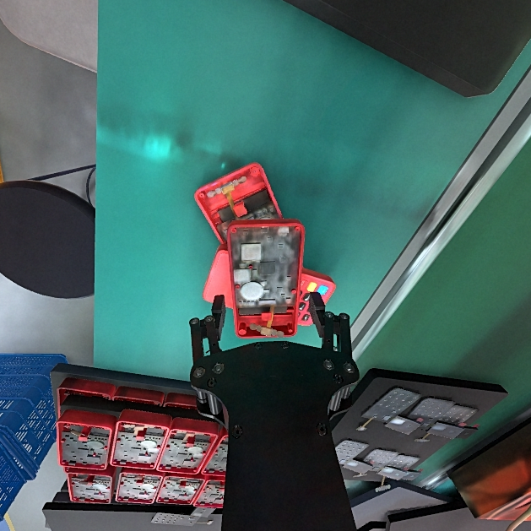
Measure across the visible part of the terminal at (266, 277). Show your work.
Actual span ≈ 6.2 cm
Edges: (230, 279), (301, 277)
Span in the image = √((301 - 230)² + (279 - 277)²) = 71 px
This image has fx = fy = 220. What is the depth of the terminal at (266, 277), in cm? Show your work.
Distance = focal length × actual span / span in the image = 220 × 6.2 / 71 = 19.2 cm
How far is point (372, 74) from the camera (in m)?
0.16
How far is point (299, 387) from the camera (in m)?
0.11
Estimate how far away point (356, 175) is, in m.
0.20
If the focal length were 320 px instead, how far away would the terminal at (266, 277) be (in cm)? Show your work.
Distance = focal length × actual span / span in the image = 320 × 6.2 / 71 = 27.9 cm
